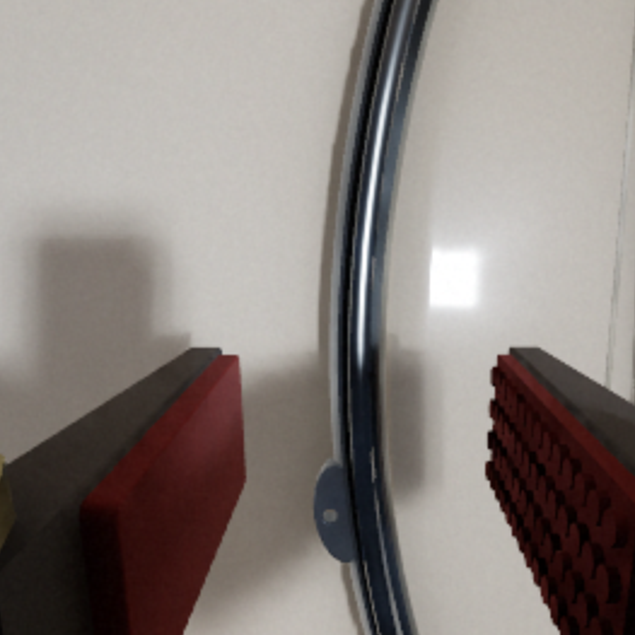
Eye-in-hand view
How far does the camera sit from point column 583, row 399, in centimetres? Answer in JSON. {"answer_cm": 7.5}
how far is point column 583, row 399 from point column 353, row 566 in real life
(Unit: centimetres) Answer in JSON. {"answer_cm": 10.6}
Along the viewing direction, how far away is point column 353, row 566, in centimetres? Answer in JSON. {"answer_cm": 16.3}
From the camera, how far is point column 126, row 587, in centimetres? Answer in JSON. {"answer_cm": 5.3}
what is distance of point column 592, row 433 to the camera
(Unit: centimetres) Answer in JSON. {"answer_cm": 6.5}
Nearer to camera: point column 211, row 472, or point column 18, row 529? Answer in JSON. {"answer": "point column 18, row 529"}
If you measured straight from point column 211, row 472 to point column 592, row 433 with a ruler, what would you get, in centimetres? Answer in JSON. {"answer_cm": 4.5}
